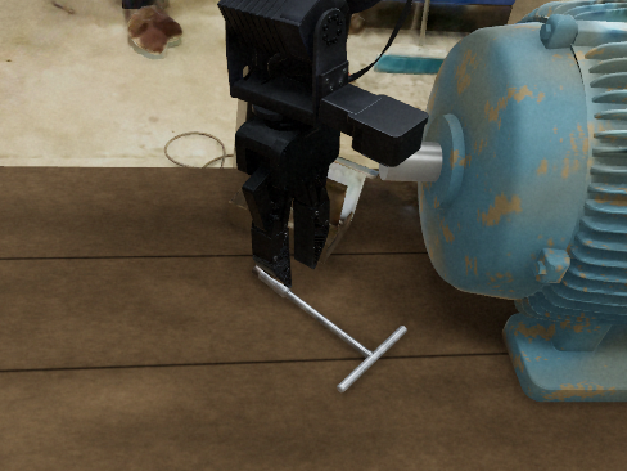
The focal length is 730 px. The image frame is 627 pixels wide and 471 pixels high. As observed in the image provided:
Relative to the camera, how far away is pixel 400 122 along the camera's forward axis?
21.67 inches

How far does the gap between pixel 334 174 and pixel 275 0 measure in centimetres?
32.1

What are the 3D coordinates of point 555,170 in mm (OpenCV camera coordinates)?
(194, -52, 605)

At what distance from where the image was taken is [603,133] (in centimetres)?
59.9

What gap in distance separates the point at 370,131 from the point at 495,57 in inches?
6.58

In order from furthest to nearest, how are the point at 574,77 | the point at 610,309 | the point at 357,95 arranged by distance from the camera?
the point at 610,309 > the point at 574,77 > the point at 357,95

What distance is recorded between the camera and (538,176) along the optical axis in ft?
1.986

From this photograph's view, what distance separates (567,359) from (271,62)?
0.417m

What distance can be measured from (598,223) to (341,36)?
0.258m

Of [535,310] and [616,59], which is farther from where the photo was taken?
[535,310]

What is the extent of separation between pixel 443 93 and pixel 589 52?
0.492ft

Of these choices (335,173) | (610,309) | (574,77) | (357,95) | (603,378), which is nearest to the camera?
(357,95)

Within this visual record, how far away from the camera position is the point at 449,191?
688 millimetres

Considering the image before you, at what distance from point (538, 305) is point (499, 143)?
172 mm

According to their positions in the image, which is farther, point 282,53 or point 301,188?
point 301,188

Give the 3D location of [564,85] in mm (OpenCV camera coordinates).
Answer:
(203, -121, 615)

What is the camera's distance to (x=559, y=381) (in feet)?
2.368

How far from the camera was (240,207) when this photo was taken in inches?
32.64

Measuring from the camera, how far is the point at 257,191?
628 mm

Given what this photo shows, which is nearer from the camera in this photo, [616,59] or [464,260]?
[616,59]

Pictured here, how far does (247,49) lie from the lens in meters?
0.629

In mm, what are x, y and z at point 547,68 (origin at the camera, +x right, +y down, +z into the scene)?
(192, -136, 622)

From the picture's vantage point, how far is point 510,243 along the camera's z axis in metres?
0.629
